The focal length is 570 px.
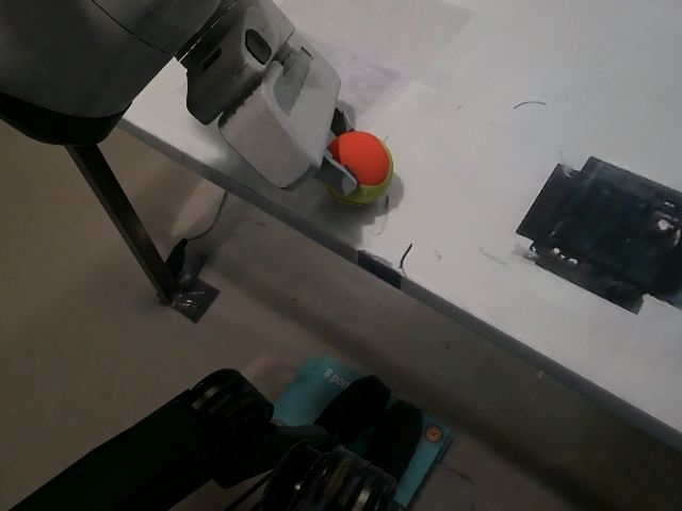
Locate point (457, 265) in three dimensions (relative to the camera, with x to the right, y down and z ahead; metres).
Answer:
(0.103, 0.009, 0.504)

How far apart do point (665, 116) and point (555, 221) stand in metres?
0.195

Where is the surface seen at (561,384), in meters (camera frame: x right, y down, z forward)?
(0.470, 0.276, 1.222)

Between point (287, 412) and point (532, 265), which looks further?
point (287, 412)

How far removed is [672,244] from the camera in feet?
1.673

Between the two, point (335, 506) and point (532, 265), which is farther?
point (335, 506)

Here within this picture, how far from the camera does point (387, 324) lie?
131.2cm

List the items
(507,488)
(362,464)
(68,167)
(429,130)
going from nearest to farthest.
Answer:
1. (429,130)
2. (362,464)
3. (507,488)
4. (68,167)

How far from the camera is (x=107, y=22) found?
331mm

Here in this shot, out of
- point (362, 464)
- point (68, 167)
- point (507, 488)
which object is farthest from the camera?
point (68, 167)

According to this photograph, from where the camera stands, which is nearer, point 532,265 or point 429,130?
point 532,265

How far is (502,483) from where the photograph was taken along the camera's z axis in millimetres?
1116

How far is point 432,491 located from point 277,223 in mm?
738

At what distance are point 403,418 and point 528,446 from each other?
26.6cm

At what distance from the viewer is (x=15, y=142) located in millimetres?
1666

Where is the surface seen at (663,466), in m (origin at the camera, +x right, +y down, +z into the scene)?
(0.634, 0.416, 1.126)

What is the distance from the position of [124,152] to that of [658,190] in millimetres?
1442

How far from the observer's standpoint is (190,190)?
1.549 metres

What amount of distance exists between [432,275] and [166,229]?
1116 millimetres

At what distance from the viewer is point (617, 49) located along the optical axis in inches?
25.93

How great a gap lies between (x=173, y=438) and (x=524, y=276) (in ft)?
1.369

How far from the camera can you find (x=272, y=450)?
732 millimetres

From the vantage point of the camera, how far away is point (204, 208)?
1513 millimetres
